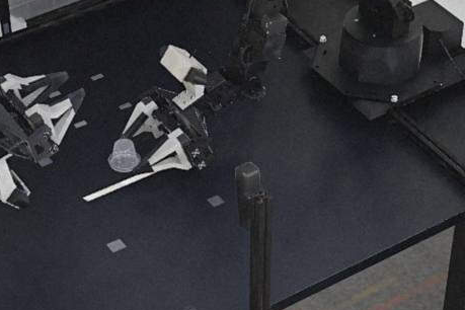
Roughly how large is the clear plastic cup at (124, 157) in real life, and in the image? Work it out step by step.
Actual size ≈ 4.4 cm
Edges: (124, 139), (124, 169)
Size in the image = 169 - 139 = 30 px
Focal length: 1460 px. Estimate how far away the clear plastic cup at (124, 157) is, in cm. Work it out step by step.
Distance from the camera = focal length × actual size / size in the image = 1460 × 4.4 / 30 = 214.1 cm
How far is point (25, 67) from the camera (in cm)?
238.1
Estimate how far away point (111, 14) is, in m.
2.488
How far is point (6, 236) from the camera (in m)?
2.085
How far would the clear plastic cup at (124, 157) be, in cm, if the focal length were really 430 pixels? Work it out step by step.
Distance from the camera = focal length × actual size / size in the image = 430 × 4.4 / 30 = 63.1 cm
